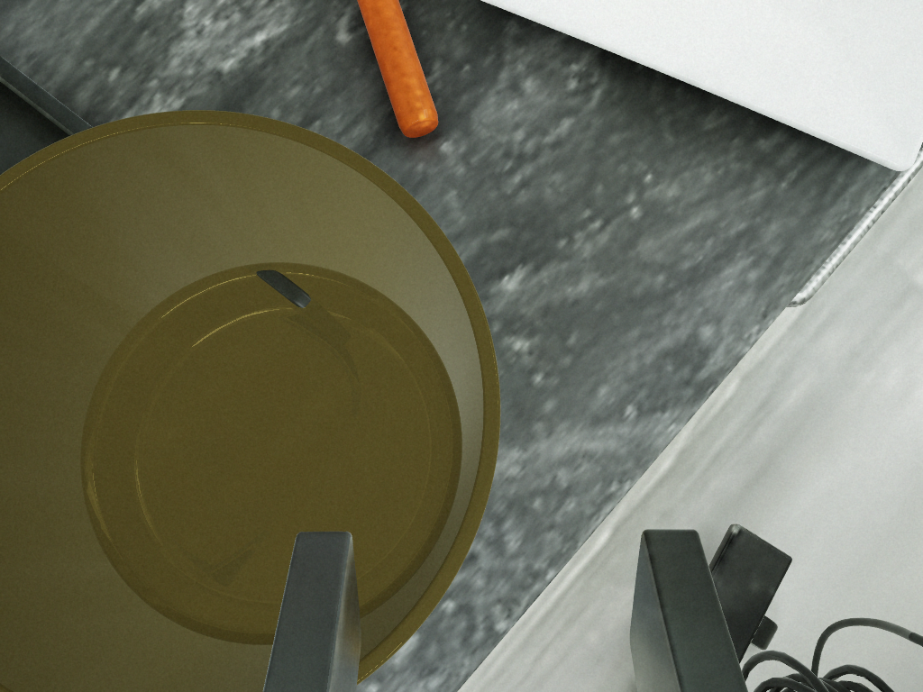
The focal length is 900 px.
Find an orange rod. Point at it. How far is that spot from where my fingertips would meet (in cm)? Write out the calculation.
Where the fingertips would meet: at (494, 580), depth ≈ 12.4 cm
Orange rod: at (406, 69), depth ≈ 26.2 cm
Ahead = object depth - fingertip depth = 26.2 - 12.4 = 13.8 cm
Right of the fingertips ≈ -2.1 cm
Down from the fingertips ≈ -11.3 cm
Total distance = √(ahead² + right² + down²) = √(13.8² + (-2.1)² + (-11.3)²) = 18.0 cm
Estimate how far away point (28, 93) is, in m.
0.243
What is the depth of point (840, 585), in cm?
108.1
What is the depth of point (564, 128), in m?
0.271
